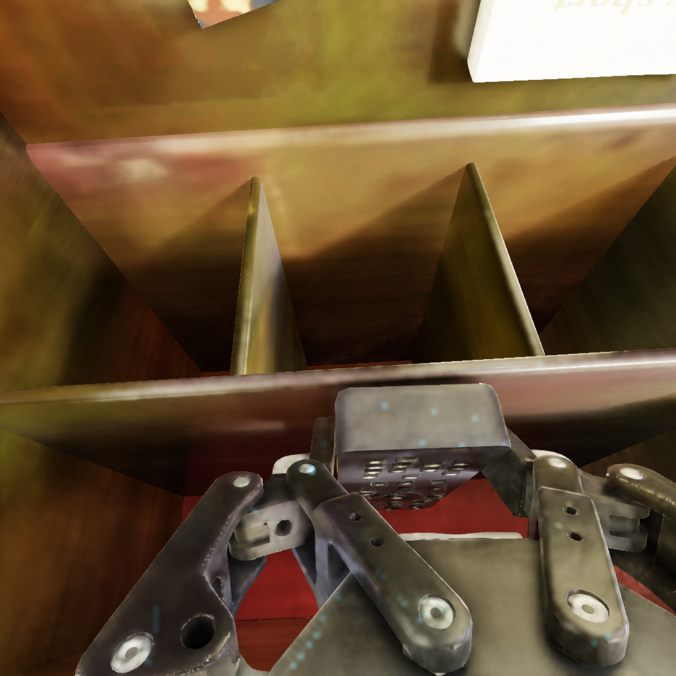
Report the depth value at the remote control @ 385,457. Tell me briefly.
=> The depth of the remote control @ 385,457 is 12.7 cm.
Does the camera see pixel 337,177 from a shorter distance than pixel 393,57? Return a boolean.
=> false
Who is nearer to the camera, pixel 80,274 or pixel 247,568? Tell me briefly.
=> Between pixel 80,274 and pixel 247,568, the one more in the foreground is pixel 247,568.
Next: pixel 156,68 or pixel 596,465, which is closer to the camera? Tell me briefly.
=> Of pixel 596,465 and pixel 156,68, the one nearer the lens is pixel 156,68.
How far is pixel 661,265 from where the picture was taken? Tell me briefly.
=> Pixel 661,265 has a depth from the camera of 23.4 cm.
